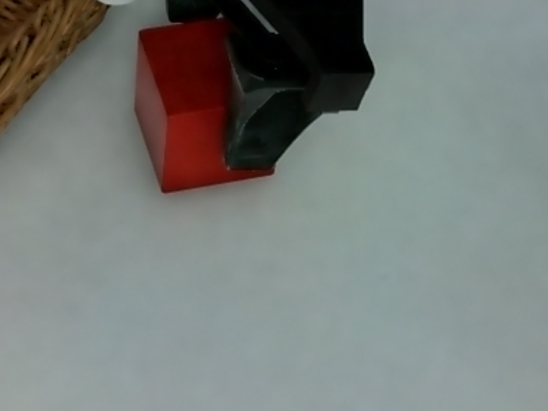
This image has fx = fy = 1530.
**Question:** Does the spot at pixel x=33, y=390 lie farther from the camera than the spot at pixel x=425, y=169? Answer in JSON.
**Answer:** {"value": false}

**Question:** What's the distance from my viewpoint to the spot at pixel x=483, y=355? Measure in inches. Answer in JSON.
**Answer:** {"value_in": 23.8}

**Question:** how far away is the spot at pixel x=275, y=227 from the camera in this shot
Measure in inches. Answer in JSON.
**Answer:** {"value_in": 25.0}

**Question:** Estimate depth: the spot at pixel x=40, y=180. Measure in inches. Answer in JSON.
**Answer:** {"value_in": 25.1}

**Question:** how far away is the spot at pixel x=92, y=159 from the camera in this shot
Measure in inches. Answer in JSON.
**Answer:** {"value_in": 25.5}

